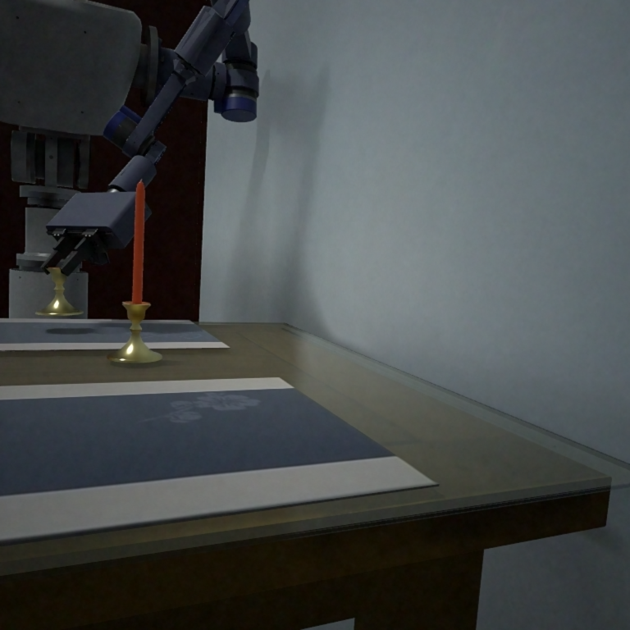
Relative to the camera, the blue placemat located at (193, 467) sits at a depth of 35.3 centimetres.
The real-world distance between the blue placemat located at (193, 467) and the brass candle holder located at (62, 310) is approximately 56.7 centimetres.
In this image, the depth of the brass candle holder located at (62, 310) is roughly 82.2 centimetres.
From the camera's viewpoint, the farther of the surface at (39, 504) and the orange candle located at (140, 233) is the orange candle located at (140, 233).
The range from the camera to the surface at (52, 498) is 29.8 centimetres.
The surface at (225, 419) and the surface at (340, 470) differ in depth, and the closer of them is the surface at (340, 470).
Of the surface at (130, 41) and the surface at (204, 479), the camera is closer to the surface at (204, 479).
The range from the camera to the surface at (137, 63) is 115.1 centimetres.
